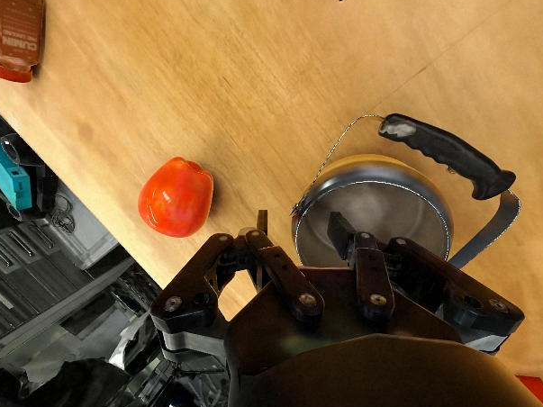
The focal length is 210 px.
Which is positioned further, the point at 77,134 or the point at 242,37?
the point at 77,134

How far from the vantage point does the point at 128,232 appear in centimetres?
34.4

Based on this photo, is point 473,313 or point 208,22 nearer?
point 473,313

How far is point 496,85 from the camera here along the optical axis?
155 millimetres

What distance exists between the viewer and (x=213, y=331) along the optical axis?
0.236 ft

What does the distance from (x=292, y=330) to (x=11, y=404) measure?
1.69 meters

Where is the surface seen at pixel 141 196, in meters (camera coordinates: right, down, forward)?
(-0.130, -0.004, 0.204)

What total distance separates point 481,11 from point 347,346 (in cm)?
21.9

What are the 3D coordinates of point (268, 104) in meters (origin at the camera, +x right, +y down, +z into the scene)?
(-0.004, -0.092, 0.206)

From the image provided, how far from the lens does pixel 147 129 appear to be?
26.0cm

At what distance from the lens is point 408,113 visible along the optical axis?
175 mm

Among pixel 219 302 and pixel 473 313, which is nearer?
pixel 473 313

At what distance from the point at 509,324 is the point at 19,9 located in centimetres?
46.4

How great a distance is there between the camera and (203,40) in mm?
206

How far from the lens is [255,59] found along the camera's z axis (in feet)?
0.65

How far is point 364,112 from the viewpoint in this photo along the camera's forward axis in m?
0.18

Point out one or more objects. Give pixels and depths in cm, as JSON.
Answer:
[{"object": "kettle", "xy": [371, 194], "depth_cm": 20.0}, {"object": "red fruit", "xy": [170, 197], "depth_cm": 19.8}]

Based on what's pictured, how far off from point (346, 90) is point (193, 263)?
0.589ft
